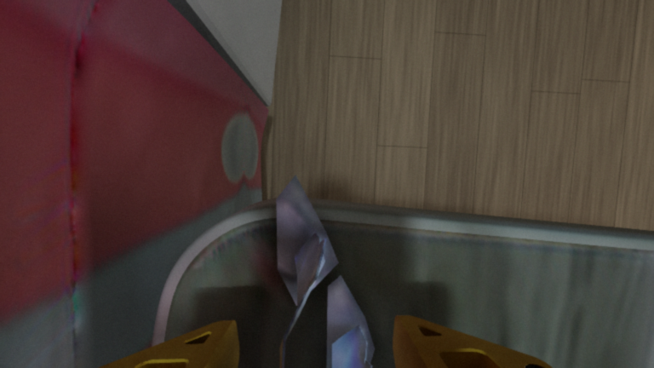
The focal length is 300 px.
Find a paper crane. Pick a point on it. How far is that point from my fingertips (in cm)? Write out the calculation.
Where the fingertips would meet: pixel (316, 328), depth ≈ 8.9 cm
Paper crane: pixel (343, 311), depth ≈ 12.2 cm
Ahead = object depth - fingertip depth = 12.2 - 8.9 = 3.3 cm
Right of the fingertips ≈ 1.0 cm
Down from the fingertips ≈ 0.9 cm
Straight-line distance = √(ahead² + right² + down²) = √(3.3² + 1.0² + 0.9²) = 3.6 cm
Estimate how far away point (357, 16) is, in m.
0.835
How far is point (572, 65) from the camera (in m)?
0.871
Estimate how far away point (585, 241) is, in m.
0.126
